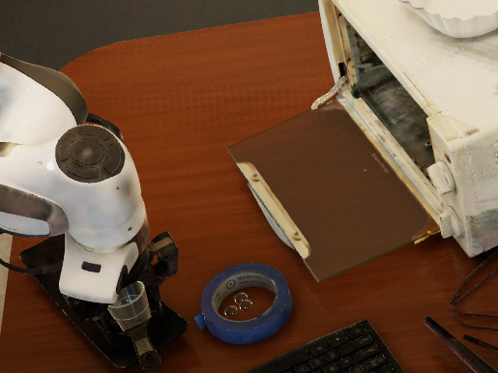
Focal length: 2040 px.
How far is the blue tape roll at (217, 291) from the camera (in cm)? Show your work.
Physical span ~ 11.0 cm
Edge pixels: (204, 289), (289, 316)
Span in pixels = sqrt((289 - 204)**2 + (316 - 289)**2) = 89 px
Distance from the camera = focal length * physical span / span in pixels = 2040 * 11.0 / 89 = 252.1 cm
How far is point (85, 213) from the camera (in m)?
2.12
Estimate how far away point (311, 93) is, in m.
2.69
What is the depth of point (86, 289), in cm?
219.0
